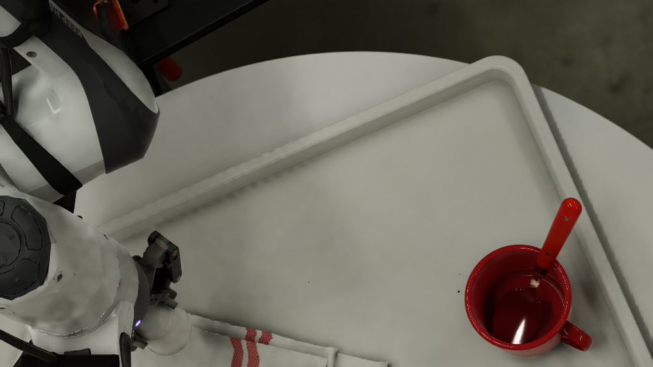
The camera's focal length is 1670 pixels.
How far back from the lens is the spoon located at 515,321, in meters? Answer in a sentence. I'd say 1.49 meters.
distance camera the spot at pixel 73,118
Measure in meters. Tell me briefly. Close to 1.17 meters.
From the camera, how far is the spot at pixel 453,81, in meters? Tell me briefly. Around 1.54 meters.
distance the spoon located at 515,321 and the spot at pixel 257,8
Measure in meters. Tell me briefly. Close to 1.05 meters.
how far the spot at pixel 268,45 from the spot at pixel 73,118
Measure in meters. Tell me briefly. Around 1.26 meters.
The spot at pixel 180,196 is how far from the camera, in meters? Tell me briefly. 1.57 meters or so.
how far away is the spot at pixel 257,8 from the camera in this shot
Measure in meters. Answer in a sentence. It's 2.44 meters away.
